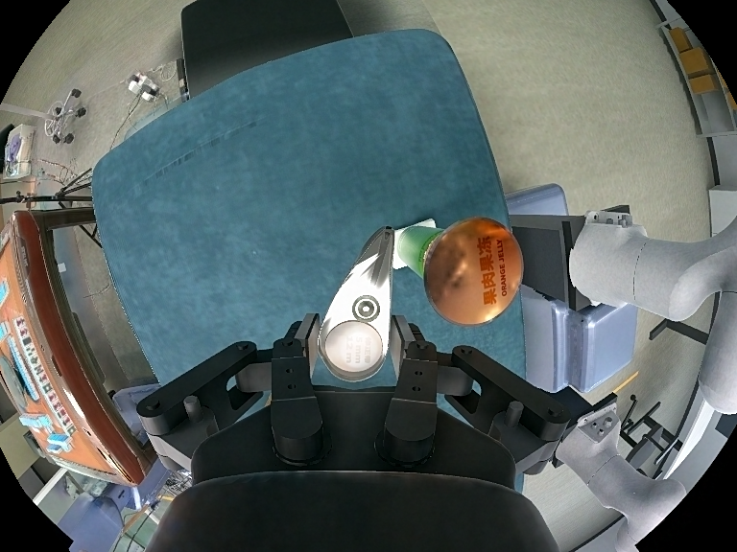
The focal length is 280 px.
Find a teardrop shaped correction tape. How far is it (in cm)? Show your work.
Location: (341, 346)
Edge pixels: (331, 301), (391, 304)
Span in the image = √((391 - 331)² + (304 - 301)²) = 60 px
Real span ≈ 3.2 cm
Distance = focal length · real span / span in the image = 280 · 3.2 / 60 = 14.9 cm
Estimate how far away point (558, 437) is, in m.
0.061
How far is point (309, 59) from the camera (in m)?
0.336
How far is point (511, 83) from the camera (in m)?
1.031
